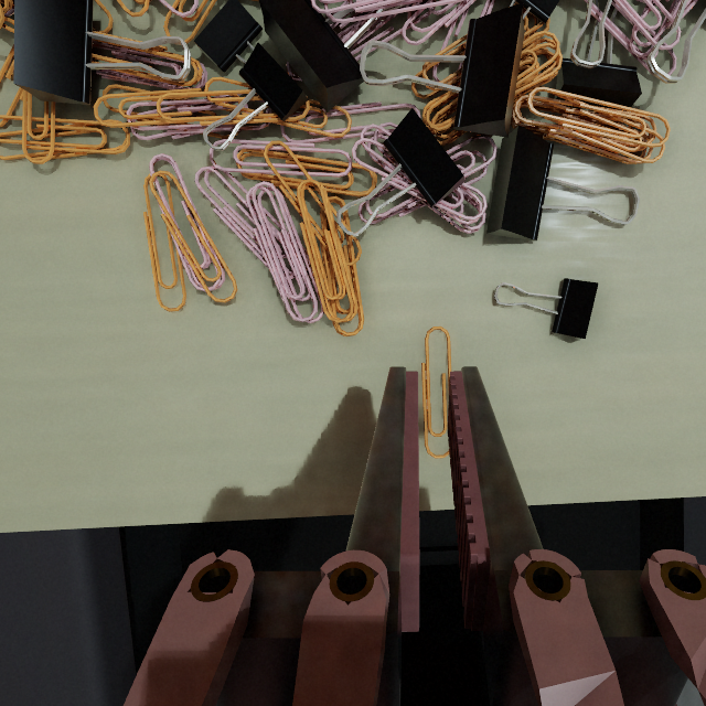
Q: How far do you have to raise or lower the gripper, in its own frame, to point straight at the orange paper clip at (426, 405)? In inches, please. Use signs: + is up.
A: -1.1
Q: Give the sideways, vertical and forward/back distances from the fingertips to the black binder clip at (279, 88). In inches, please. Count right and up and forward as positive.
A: (-1.8, 2.8, 2.7)
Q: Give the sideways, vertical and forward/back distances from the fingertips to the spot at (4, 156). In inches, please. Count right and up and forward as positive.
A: (-5.7, 2.0, 2.9)
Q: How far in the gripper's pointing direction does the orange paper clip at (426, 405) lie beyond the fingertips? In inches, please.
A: 1.5
